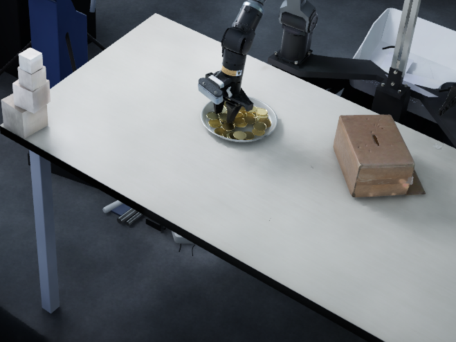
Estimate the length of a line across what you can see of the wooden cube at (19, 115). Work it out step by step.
True size ≈ 11.8 cm
Edges: (2, 110), (47, 125)
Apparent size = sqrt((47 - 2)^2 + (125 - 110)^2) = 47 px
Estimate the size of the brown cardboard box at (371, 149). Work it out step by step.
True size ≈ 21.7 cm
Edges: (358, 115), (388, 195)
Apparent size = sqrt((388 - 358)^2 + (195 - 115)^2) = 85 px
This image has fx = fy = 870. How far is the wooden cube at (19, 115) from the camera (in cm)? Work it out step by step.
Depth = focal length * true size / apparent size = 870 * 11.8 / 47 = 218.4 cm
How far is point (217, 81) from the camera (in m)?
2.146
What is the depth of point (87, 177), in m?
2.077
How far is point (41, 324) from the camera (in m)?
2.659
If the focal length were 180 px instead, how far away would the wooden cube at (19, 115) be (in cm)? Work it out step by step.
Depth = focal length * true size / apparent size = 180 * 11.8 / 47 = 45.2 cm
